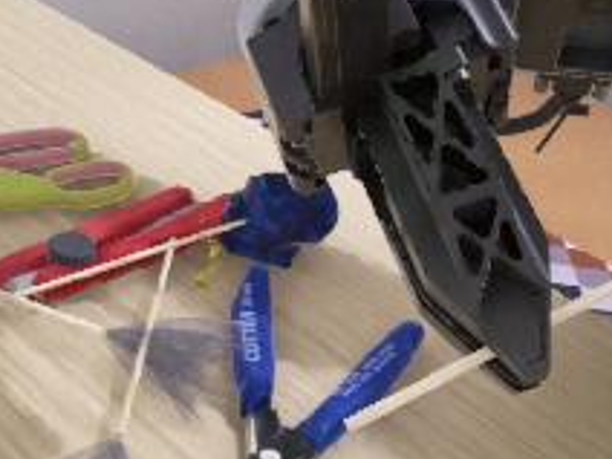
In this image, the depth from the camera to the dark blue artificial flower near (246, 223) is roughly 17.2 inches.
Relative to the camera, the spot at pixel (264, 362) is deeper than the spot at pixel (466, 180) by 5.6 inches.
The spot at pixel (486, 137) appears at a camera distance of 8.6 inches.
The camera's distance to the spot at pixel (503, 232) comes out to 8.1 inches.
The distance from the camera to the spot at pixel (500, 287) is 8.0 inches.
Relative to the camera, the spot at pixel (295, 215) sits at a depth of 16.9 inches.
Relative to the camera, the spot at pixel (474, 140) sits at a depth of 8.2 inches.
